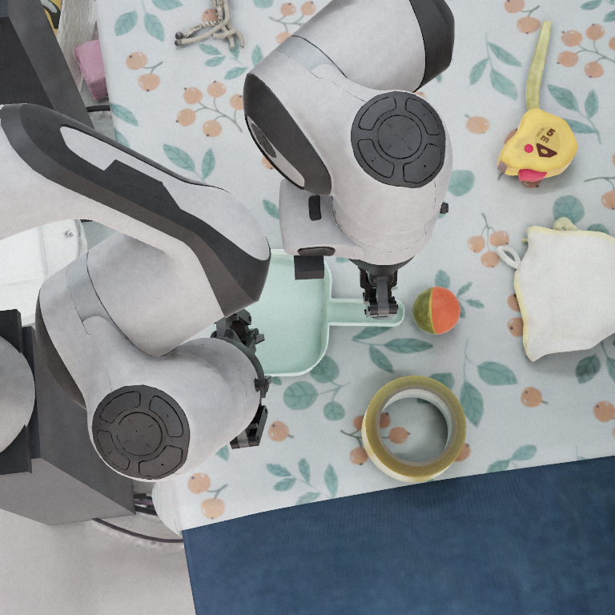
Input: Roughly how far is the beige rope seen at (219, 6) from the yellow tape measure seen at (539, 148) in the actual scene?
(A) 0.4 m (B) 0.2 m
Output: (A) 0.4 m
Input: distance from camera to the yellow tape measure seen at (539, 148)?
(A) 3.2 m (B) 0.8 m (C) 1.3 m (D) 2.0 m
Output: (C) 1.3 m
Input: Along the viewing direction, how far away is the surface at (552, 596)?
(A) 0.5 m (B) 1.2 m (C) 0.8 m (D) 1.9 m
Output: (B) 1.2 m
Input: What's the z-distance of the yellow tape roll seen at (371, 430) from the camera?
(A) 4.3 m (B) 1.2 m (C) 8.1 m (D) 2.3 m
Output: (B) 1.2 m
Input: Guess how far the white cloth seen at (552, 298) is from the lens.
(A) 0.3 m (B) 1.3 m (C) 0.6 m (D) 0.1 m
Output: (B) 1.3 m
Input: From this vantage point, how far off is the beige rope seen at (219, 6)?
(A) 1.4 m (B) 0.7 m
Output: (A) 1.4 m
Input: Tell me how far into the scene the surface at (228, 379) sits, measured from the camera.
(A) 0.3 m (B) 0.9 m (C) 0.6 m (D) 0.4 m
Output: (B) 0.9 m
